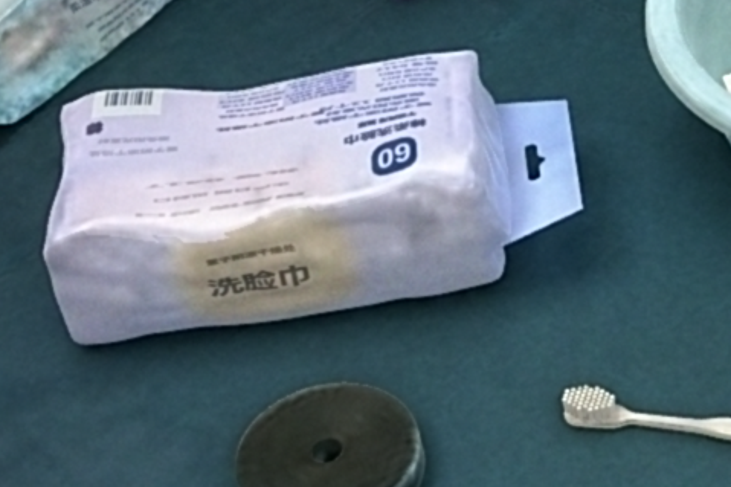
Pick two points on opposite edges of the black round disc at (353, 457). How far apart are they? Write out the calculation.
True size: about 8.6 cm
Edges: (239, 486), (421, 441)
Size in pixels = sqrt((421 - 239)^2 + (486 - 441)^2) = 187 px
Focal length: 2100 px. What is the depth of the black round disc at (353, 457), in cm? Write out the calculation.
Depth = focal length * true size / size in pixels = 2100 * 8.6 / 187 = 96.6 cm
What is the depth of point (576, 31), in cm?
120.0
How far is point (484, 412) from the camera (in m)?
1.011
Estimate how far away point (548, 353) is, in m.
1.033
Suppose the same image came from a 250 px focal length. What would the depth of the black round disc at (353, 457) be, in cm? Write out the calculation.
Depth = focal length * true size / size in pixels = 250 * 8.6 / 187 = 11.5 cm
